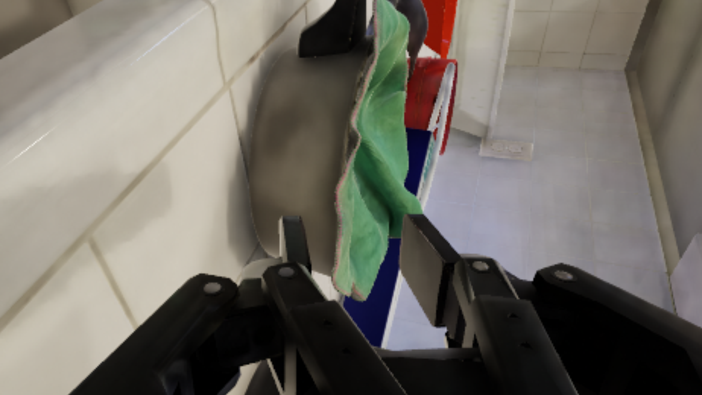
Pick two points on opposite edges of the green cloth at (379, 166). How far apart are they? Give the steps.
Physical size ~ 17.0 cm
Opposite edges: (376, 277), (386, 0)
Size in pixels = sqrt((386 - 376)**2 + (277 - 0)**2) = 277 px
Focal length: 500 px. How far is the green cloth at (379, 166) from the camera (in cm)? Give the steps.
Distance from the camera = focal length * physical size / size in pixels = 500 * 17.0 / 277 = 30.7 cm
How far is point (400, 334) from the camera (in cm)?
82.9
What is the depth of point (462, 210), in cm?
104.0
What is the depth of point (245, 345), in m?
0.121
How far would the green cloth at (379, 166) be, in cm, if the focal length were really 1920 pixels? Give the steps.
Distance from the camera = focal length * physical size / size in pixels = 1920 * 17.0 / 277 = 117.8 cm
